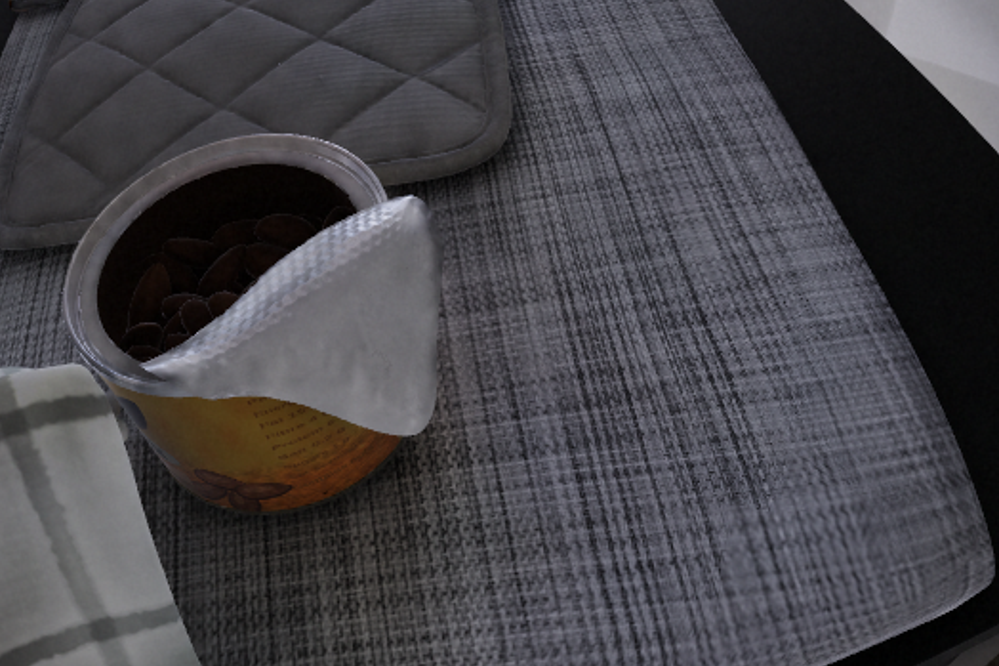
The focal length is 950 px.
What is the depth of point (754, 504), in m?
0.234
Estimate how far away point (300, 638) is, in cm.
23.7
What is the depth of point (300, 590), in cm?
24.5
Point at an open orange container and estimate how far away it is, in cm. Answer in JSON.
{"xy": [346, 373], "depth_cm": 20.5}
